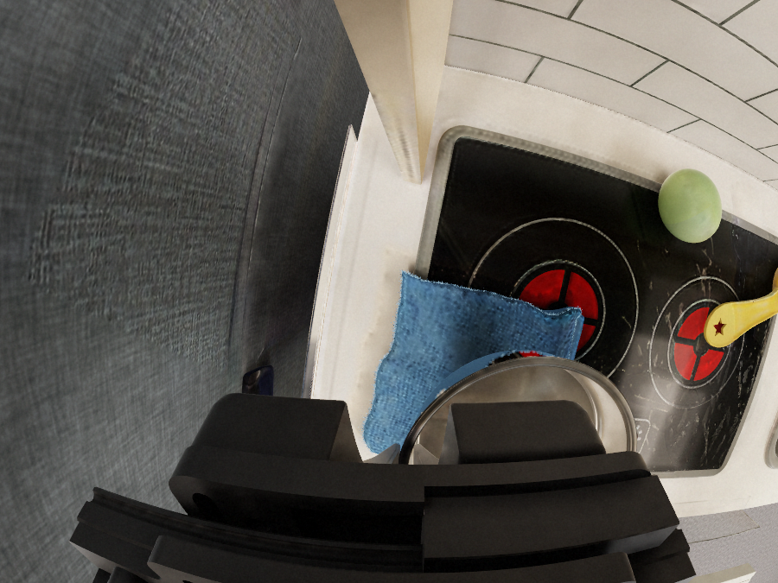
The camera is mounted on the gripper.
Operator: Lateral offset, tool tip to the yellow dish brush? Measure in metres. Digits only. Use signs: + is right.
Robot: 0.229
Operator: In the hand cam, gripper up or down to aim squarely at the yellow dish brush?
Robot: up
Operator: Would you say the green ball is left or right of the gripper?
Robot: right
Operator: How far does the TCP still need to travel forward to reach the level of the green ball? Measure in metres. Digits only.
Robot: 0.065
